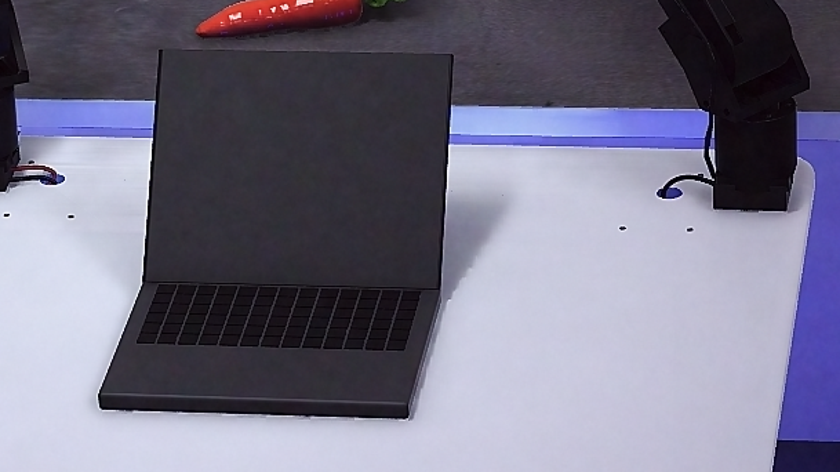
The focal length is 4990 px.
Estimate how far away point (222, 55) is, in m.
3.68
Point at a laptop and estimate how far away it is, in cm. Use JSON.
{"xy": [349, 287], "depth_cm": 361.5}
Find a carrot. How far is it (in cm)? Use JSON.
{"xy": [323, 13], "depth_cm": 402.7}
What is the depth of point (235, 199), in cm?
365.0
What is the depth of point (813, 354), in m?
4.82
